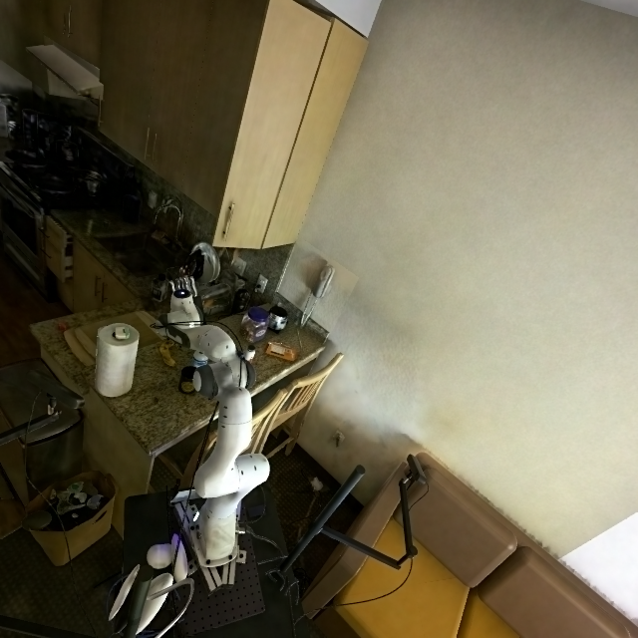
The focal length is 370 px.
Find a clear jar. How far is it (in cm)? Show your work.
Pixel: (248, 325)
Endpoints: (240, 325), (264, 333)
Apparent span = sqrt((264 - 240)**2 + (333 - 325)**2) = 25 px
Actual span ~ 14.4 cm
Depth = focal length * actual span / apparent span = 370 * 14.4 / 25 = 213.1 cm
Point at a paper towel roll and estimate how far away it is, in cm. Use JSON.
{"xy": [111, 350], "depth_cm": 135.3}
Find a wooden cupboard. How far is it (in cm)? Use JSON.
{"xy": [298, 38], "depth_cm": 141.8}
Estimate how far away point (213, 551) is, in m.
1.286
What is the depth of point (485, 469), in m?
1.930
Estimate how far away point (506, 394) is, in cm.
176.2
